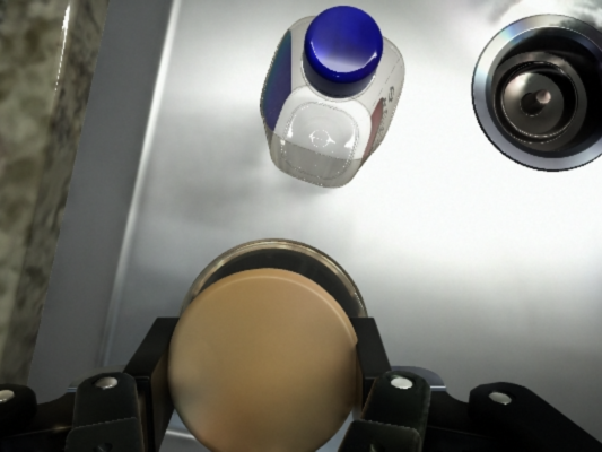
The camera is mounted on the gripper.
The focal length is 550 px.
**The point at (600, 215) is how far from the camera?
[A] 221 millimetres [B] 394 millimetres**
B

**what's the real distance the point at (52, 71) to the point at (481, 23)
[A] 483 millimetres [B] 1202 millimetres [C] 306 millimetres [D] 762 millimetres**
C

**What is the distance between the point at (234, 355) and the point at (576, 414), measured point to point?
[A] 337 millimetres [B] 221 millimetres**
A

**Does the camera see the point at (52, 71) from a shorter distance than the point at (479, 114)?
[A] Yes [B] No**
A

